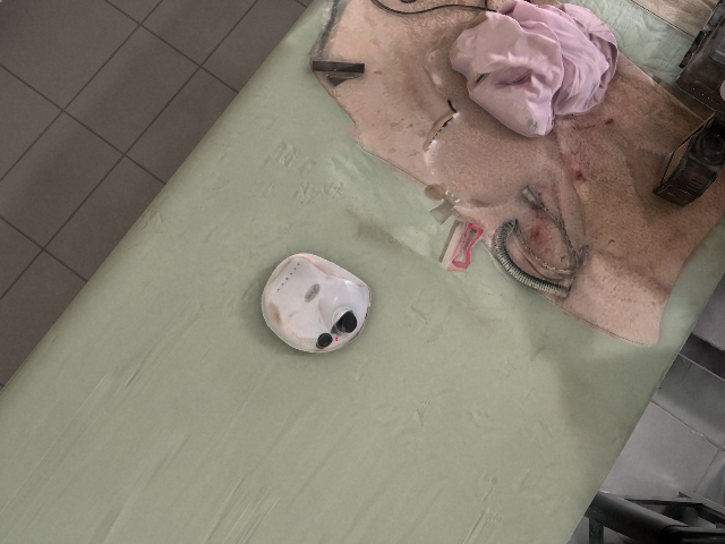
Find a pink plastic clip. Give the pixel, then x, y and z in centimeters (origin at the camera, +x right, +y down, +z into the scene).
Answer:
[467, 260], at (15.6, -1.8, 111.8)

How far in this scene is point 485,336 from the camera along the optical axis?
1097 millimetres

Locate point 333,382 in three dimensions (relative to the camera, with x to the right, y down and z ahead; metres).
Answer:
(-0.041, 0.158, 1.072)

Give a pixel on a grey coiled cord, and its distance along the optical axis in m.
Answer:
(501, 246), 1.109 m

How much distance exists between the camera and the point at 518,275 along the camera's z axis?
110.3 cm

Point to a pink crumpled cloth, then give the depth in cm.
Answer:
[532,70], 108.7 cm

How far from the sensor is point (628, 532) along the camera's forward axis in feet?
4.648

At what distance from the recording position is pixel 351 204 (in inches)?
44.56

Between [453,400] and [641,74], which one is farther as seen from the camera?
[641,74]

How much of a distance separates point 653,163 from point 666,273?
17.4 cm

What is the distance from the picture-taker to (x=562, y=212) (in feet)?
3.734

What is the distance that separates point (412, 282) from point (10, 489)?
2.049ft

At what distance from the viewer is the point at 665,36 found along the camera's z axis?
4.009 feet

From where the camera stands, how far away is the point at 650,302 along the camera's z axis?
111.5 centimetres

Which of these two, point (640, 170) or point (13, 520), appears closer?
point (13, 520)

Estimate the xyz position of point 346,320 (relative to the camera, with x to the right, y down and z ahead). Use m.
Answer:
(-0.022, 0.065, 1.021)

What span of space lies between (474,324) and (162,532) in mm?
520

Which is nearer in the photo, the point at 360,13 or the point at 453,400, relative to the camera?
the point at 453,400

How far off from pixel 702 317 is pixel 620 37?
0.624 meters

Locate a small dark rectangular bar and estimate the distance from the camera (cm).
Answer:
(355, 67), 116.1 cm

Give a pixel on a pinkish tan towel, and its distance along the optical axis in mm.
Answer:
(467, 162), 1152 mm

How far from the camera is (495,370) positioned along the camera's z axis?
1.086 meters
